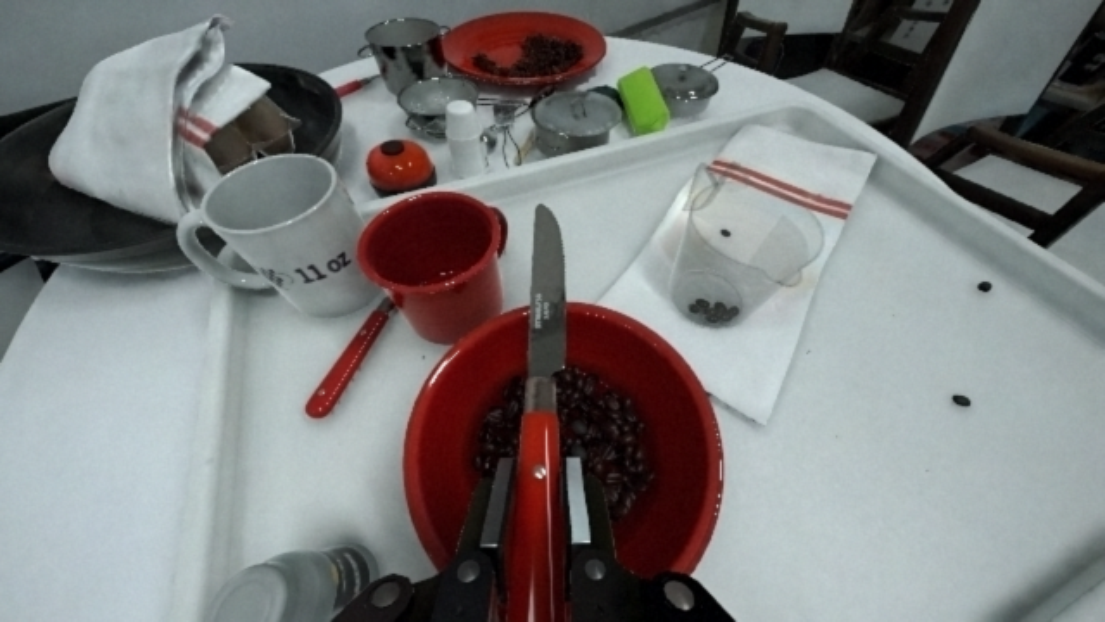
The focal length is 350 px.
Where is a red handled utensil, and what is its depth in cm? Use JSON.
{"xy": [544, 356], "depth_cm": 15.1}
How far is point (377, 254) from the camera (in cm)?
24.1
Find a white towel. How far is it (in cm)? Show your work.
Location: (140, 140)
Edge pixels: (111, 203), (215, 13)
Apparent span = √((215 − 111)² + (203 − 13)²) = 217 px
Physical span ≈ 20.3 cm
Depth = focal length × physical span / apparent span = 350 × 20.3 / 217 = 32.7 cm
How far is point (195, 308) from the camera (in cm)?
29.9
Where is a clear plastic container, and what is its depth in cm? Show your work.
Location: (732, 265)
Edge pixels: (685, 224), (790, 288)
Apparent span = √((790 − 685)² + (288 − 224)²) = 123 px
Physical span ≈ 7.2 cm
Depth = focal length × physical span / apparent span = 350 × 7.2 / 123 = 20.5 cm
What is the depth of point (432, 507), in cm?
17.1
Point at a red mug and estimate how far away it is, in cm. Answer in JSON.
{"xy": [467, 244], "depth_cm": 28.9}
